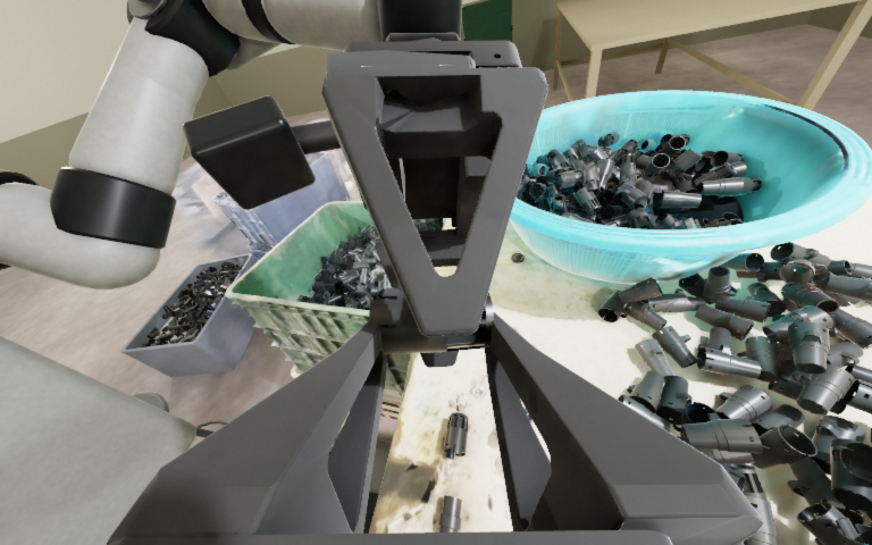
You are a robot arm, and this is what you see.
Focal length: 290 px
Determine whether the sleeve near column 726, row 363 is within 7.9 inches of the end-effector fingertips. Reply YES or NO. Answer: NO
